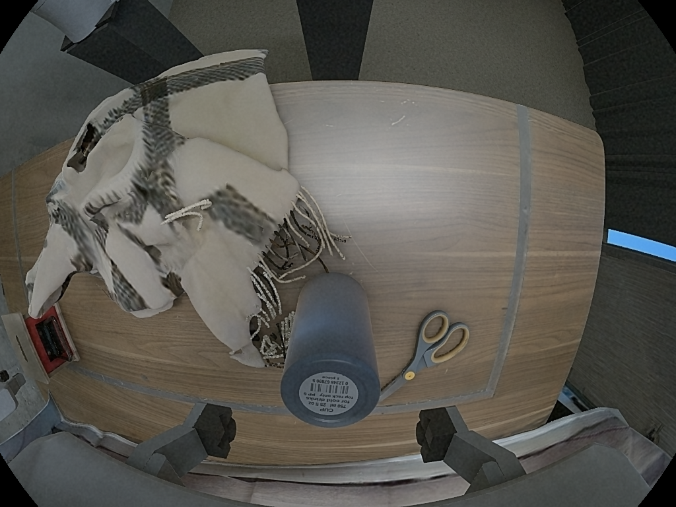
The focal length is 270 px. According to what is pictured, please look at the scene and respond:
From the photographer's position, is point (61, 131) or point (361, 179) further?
point (61, 131)

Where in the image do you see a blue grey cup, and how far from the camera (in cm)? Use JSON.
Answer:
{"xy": [346, 370], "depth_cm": 16.3}

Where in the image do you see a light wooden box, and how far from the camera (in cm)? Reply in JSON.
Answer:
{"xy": [70, 340], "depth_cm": 34.9}

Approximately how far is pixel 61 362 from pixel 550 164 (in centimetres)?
95.5

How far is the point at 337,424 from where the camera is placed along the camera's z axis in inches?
6.83

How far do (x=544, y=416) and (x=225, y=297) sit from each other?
676 millimetres

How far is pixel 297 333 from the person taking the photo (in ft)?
0.688

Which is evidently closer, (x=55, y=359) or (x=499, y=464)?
(x=499, y=464)

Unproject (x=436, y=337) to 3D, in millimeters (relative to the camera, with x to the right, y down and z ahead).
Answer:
(134, 113, 339)

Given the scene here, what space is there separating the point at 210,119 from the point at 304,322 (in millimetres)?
244

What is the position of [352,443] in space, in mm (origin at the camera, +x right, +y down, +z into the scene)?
(25, 330, 390)

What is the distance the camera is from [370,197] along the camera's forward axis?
1.022ft

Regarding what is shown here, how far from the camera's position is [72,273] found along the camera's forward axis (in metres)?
0.220

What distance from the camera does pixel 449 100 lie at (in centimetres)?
28.7

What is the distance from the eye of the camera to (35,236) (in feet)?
1.026

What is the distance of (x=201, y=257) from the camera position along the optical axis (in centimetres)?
26.7

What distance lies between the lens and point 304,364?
163 millimetres

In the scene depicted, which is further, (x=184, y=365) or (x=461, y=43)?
(x=461, y=43)

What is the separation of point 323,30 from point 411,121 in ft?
1.216
